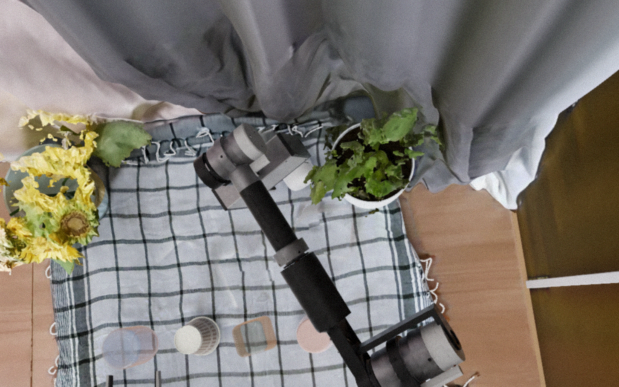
<question>Report the depth value at the clear square cup near 254,336.
(A) 0.951m (B) 0.450m (C) 0.100m (D) 0.213m</question>
<answer>A</answer>
<question>Give me the range from the camera to the white plant pot near 353,162.
(A) 0.393m (B) 0.584m (C) 0.867m (D) 0.265m</question>
<answer>C</answer>
<question>Looking at this photo, is point 340,248 or the yellow flower bouquet near 76,225 farther from where the picture was taken?
(A) the yellow flower bouquet near 76,225 (B) point 340,248</question>
<answer>B</answer>
<question>Length of the straight line joining the brown checked paper cup near 200,338 and the yellow flower bouquet near 76,225?
(A) 0.625m (B) 0.288m</question>
<answer>B</answer>
